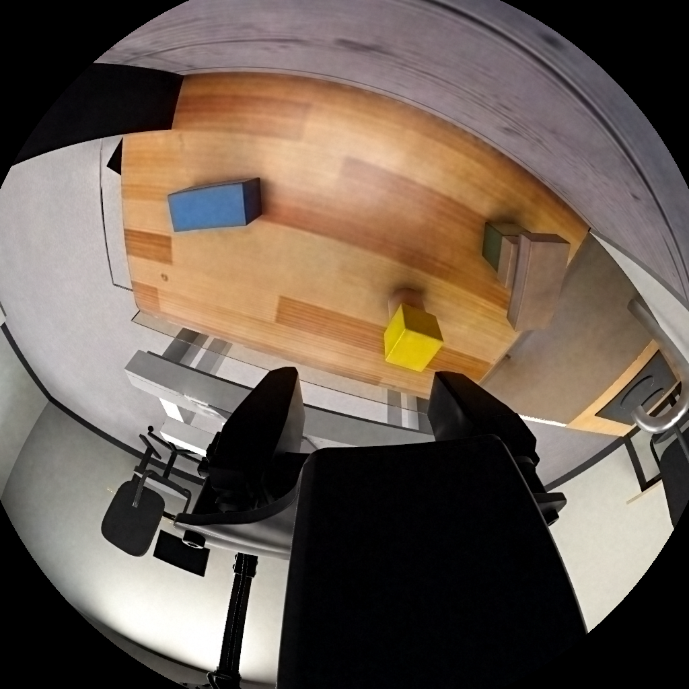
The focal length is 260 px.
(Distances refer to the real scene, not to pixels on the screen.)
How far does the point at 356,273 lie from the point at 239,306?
0.108 m

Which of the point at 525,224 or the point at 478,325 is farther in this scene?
the point at 478,325

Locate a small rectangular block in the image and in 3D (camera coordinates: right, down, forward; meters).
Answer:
(506, 251), at (0.096, -0.055, 0.127)

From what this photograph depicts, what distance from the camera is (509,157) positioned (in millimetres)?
115

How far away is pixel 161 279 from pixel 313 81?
211 millimetres

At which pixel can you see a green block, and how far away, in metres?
(491,231), 0.142 metres

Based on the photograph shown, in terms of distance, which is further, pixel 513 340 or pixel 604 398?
pixel 604 398

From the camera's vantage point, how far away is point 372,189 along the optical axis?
0.147 meters

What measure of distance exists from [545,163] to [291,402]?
0.164m

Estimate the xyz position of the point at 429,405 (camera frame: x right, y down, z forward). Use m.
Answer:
(0.035, 0.025, 0.101)

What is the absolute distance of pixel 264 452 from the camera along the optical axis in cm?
5.8

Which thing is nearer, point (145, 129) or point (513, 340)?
point (145, 129)

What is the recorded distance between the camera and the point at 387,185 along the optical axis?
144mm

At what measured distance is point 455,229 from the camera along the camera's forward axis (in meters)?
0.158

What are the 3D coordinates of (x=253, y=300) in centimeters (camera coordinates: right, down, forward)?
(-7.9, -3.8, 21.3)

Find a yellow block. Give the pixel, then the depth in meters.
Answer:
(415,331), 0.148 meters

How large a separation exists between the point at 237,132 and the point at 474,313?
0.229 meters

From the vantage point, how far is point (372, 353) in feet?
0.797

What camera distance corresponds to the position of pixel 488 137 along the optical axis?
0.328 feet

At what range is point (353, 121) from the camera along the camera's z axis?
117 millimetres

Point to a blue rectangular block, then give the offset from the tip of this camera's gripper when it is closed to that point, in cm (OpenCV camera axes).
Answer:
[218, 208], offset (-8.8, -10.3, 3.0)
